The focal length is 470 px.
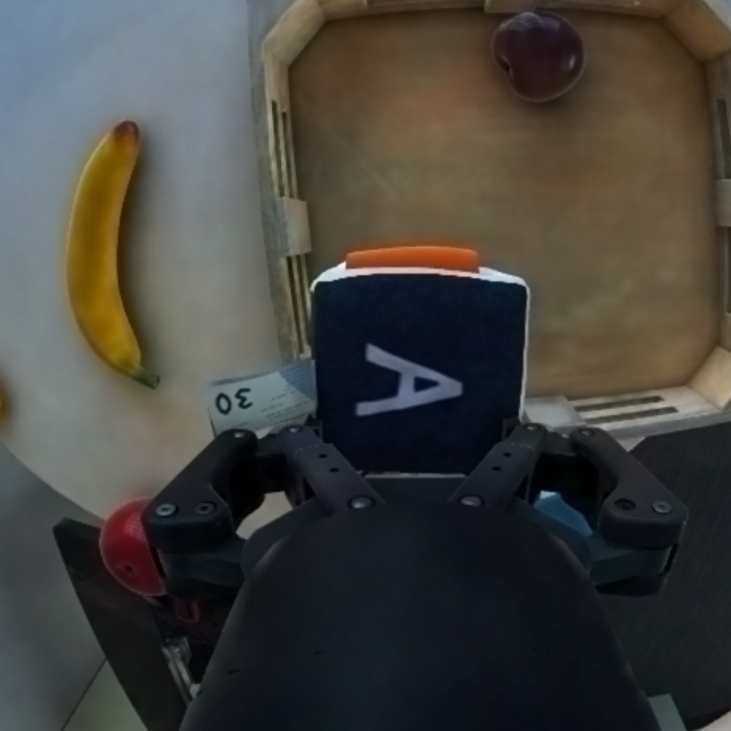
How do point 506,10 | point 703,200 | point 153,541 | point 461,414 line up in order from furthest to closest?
1. point 703,200
2. point 506,10
3. point 461,414
4. point 153,541

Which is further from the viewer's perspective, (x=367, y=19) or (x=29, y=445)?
(x=29, y=445)

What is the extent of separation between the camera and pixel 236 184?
0.280 meters

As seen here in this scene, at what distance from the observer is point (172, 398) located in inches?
13.00

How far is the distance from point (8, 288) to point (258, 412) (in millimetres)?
330

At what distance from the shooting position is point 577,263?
0.869ft

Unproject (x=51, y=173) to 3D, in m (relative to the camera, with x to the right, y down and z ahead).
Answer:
(-0.252, -0.146, 0.291)

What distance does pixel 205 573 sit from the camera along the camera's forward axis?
0.107 m

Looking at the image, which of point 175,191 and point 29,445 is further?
point 29,445

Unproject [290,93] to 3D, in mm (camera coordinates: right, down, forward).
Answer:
(-50, -168, 254)

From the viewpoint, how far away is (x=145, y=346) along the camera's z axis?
32.1cm

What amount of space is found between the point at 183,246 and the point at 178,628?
46.7 centimetres

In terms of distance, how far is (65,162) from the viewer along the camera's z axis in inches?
11.30

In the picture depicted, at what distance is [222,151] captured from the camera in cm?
27.5

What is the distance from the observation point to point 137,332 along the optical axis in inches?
12.53

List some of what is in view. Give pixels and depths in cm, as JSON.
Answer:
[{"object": "yellow banana", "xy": [96, 183], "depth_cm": 25.3}, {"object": "dark plum", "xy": [552, 41], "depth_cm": 18.5}]

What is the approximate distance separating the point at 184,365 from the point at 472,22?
301mm

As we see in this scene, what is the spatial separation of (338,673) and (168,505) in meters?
0.083
